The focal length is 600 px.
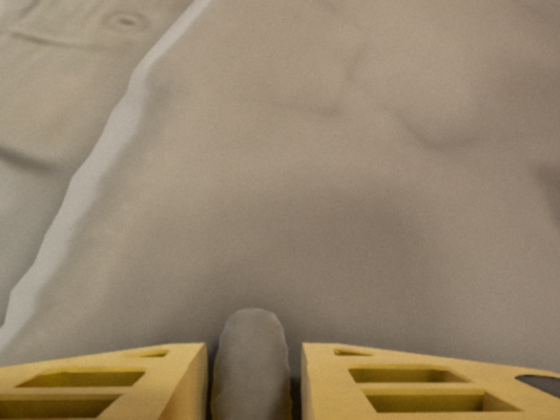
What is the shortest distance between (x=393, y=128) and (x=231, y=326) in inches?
3.16

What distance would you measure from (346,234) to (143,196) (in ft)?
0.13

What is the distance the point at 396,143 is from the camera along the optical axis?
140mm

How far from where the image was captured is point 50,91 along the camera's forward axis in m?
0.15

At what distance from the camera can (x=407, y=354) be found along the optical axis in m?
0.07

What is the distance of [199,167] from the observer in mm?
120

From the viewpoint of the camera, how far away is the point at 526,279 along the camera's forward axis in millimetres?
106

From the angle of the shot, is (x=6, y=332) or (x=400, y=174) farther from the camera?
(x=400, y=174)

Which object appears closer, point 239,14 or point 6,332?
point 6,332

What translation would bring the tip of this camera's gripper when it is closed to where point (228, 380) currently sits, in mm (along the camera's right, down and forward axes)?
(-3, -3, -14)

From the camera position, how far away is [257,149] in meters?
0.13

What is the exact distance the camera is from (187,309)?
0.312ft

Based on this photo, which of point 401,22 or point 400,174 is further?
point 401,22

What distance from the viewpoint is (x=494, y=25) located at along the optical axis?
16.4 centimetres

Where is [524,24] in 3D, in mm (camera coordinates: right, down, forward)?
(69, -52, 169)

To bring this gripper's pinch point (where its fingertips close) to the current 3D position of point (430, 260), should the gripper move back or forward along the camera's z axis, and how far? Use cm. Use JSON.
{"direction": "forward", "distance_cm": 2.2}

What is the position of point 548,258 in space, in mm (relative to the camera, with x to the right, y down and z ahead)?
(49, 9, 110)

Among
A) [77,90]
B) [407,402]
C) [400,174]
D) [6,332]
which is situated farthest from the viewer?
[77,90]

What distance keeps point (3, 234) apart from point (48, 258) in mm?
17

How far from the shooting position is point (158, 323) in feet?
0.30

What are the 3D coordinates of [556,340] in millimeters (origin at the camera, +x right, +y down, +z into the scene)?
(46, 22, 99)

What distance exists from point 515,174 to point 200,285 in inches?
3.02

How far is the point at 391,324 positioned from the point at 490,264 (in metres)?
0.02

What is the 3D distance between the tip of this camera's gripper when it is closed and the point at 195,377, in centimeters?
1.7

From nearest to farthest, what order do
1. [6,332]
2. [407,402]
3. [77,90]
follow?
1. [407,402]
2. [6,332]
3. [77,90]

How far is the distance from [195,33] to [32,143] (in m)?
0.05

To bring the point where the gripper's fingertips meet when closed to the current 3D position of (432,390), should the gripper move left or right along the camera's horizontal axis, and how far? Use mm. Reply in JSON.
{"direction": "right", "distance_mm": 17}
